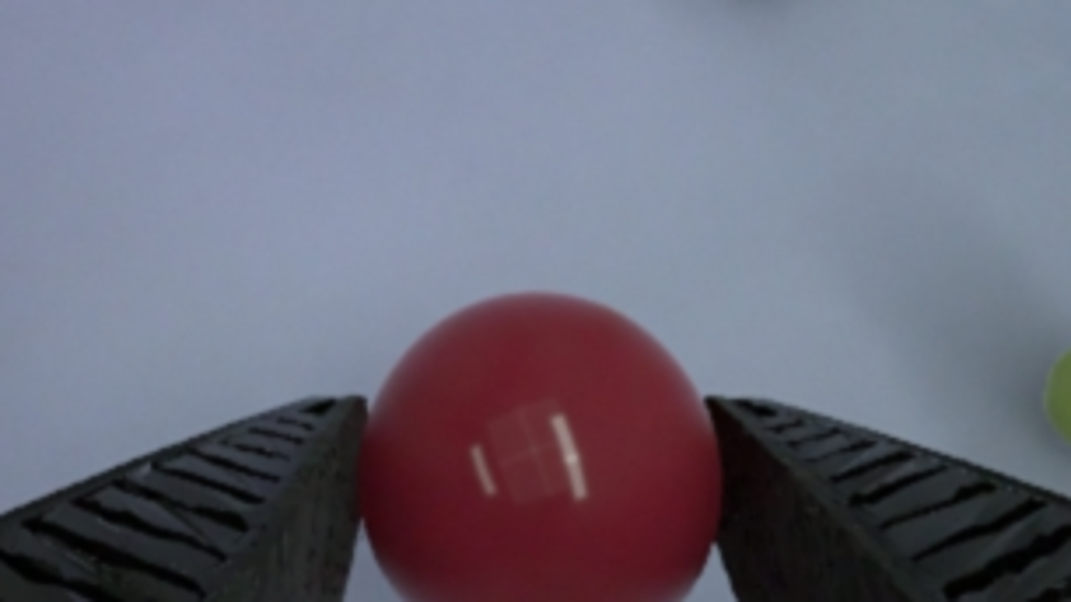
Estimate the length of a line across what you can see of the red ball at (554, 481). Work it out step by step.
Physical size ≈ 3.1 cm
Edges: (357, 481), (720, 481)
Size in pixels = 720 - 357 = 363 px
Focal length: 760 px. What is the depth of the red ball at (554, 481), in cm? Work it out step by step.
Depth = focal length * physical size / size in pixels = 760 * 3.1 / 363 = 6.5 cm
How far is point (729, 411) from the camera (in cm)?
7.2
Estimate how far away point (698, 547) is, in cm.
6.4
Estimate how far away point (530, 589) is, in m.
0.058
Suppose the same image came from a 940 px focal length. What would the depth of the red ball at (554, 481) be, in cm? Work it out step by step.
Depth = focal length * physical size / size in pixels = 940 * 3.1 / 363 = 8.0 cm
